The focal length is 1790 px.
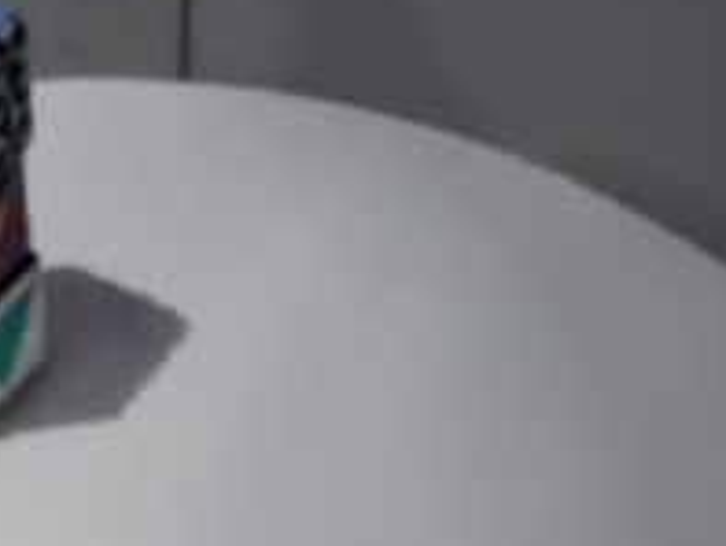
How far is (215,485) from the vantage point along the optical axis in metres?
0.936

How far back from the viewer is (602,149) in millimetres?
1709

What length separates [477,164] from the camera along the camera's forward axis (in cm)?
112.9

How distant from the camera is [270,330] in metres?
1.015

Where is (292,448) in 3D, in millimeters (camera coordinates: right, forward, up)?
(-38, 958, -93)

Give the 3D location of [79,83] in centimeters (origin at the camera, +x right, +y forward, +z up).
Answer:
(-18.3, 114.9, 12.2)

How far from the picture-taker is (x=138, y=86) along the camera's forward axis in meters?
1.151

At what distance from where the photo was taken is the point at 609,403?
3.283 feet

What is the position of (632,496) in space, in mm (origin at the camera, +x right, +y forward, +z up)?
(143, 957, -118)

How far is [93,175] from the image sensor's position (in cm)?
109.0

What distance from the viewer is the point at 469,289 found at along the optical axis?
1.052 metres

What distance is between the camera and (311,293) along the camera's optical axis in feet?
3.407
